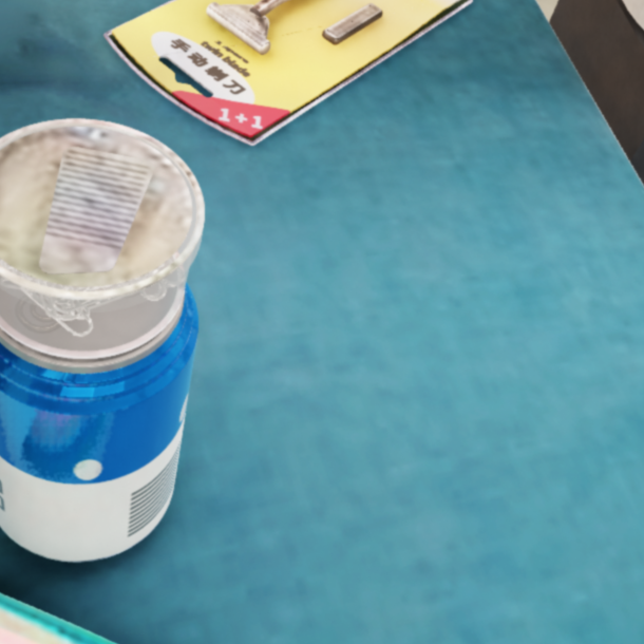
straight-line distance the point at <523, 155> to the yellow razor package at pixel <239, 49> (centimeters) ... 15
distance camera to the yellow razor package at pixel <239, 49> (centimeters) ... 54
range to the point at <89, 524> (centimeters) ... 33
